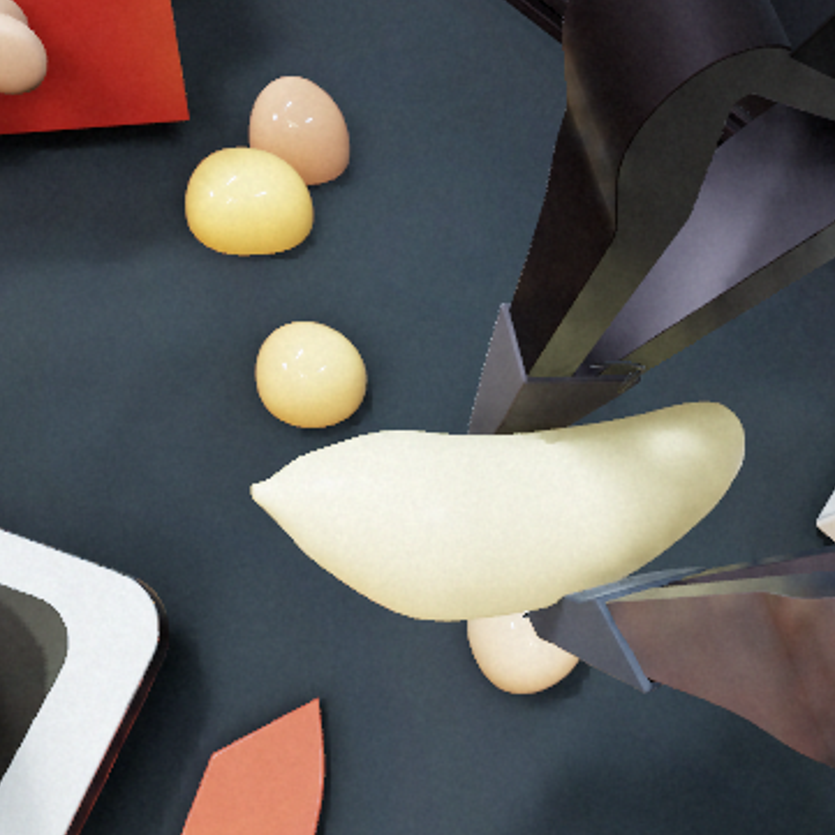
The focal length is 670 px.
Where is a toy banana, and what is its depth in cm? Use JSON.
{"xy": [424, 503], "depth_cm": 8.6}
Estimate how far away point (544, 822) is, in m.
0.227
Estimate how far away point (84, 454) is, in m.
0.229
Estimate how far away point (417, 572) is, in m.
0.088
